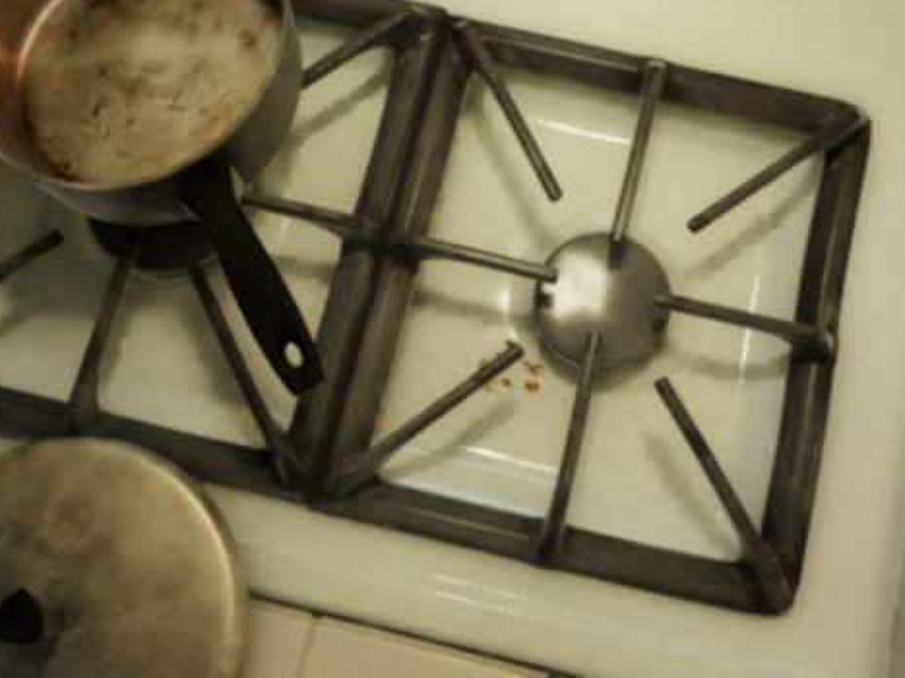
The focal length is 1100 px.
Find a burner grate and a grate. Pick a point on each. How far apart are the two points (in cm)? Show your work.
Burner grate: pixel (303, 450), depth ≈ 52.0 cm
Grate: pixel (776, 576), depth ≈ 48.9 cm
Offset in the image plane ≈ 22.1 cm
Depth offset = 52.0 − 48.9 = 3.1 cm
Total distance = √(offset in the image plane² + depth offset²) = √(22.1² + 3.1²) = 22.3 cm
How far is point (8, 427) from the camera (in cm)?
52.2
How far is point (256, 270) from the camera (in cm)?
46.8
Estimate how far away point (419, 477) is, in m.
0.532
